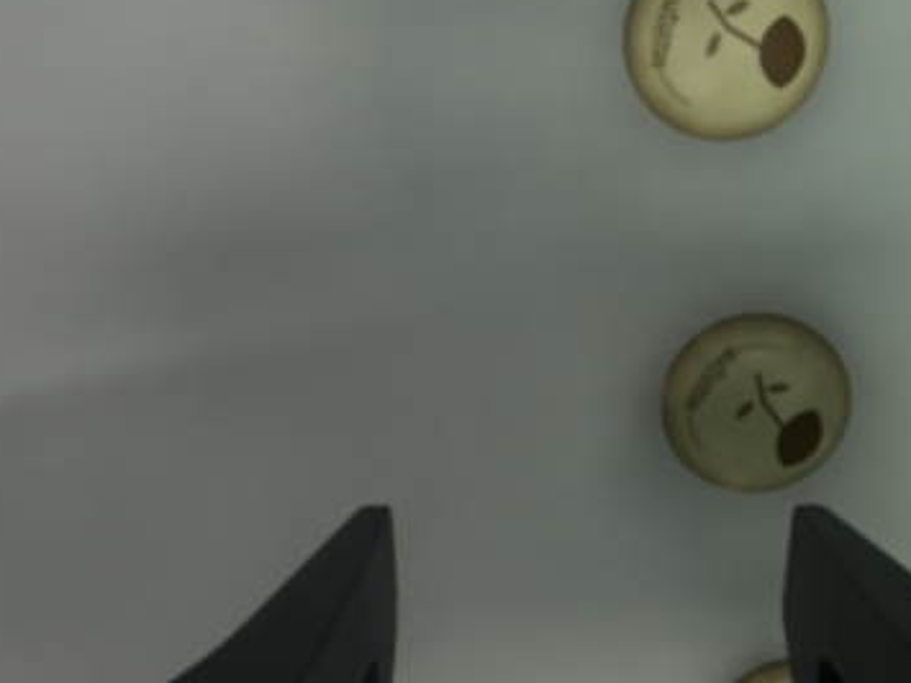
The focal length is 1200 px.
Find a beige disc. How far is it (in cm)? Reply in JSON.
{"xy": [727, 34], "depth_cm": 14.4}
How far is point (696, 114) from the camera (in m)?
0.15
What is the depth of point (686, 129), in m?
0.15
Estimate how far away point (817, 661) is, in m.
0.11
